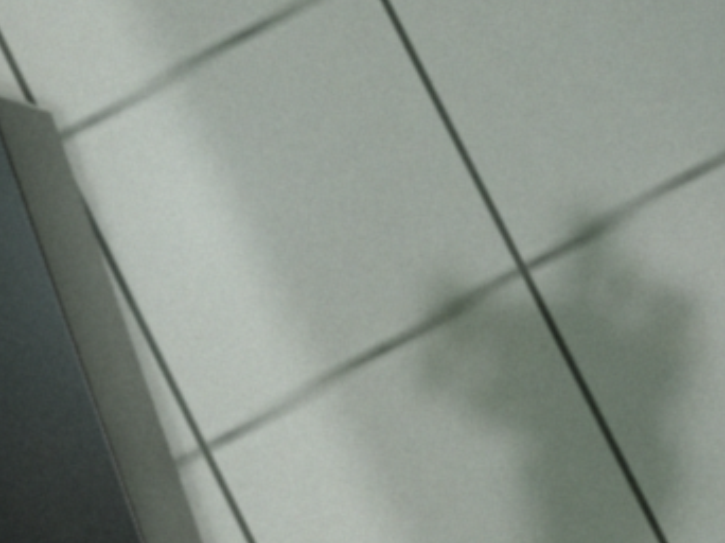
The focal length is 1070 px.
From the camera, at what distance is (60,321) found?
0.836 meters

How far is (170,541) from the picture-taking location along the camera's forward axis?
93.7 cm

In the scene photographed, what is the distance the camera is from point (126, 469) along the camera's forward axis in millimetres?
868

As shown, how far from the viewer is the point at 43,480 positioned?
0.845 metres

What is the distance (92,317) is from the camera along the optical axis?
0.922m

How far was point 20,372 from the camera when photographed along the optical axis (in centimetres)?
83.8

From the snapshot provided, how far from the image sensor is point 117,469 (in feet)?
2.780

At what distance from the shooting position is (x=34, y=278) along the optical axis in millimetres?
833

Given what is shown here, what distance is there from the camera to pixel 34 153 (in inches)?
35.82
